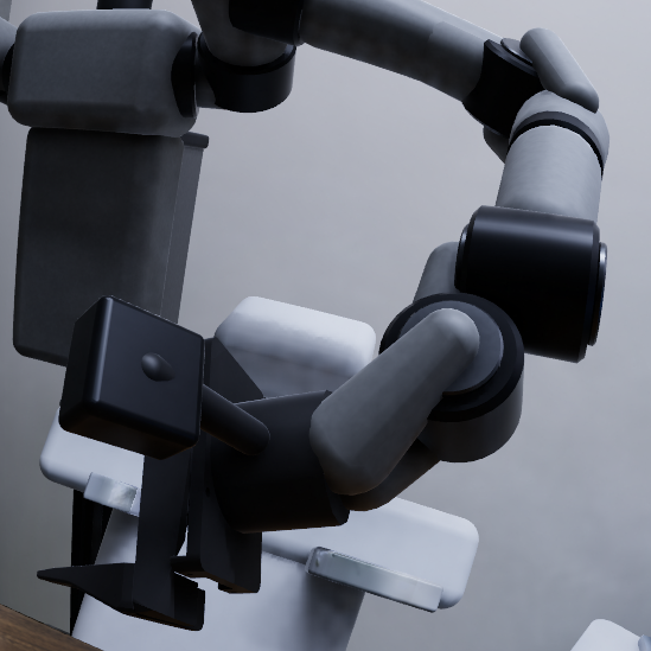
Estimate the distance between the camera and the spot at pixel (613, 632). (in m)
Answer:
Roughly 0.973 m.
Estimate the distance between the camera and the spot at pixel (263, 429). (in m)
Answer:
Roughly 0.233 m.
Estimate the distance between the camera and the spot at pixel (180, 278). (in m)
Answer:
Roughly 0.856 m.
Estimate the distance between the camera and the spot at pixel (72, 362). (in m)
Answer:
Roughly 0.183 m.
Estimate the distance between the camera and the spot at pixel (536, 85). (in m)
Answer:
Roughly 0.441 m.
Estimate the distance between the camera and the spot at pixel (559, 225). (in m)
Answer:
Roughly 0.252 m.
